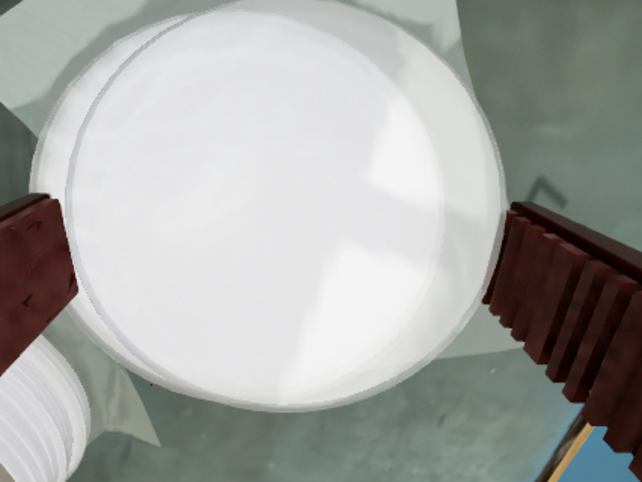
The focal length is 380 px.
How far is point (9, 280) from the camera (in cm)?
6.0
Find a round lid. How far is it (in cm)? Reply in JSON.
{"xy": [226, 265], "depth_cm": 7.6}
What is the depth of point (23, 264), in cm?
6.3
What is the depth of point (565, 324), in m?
0.06
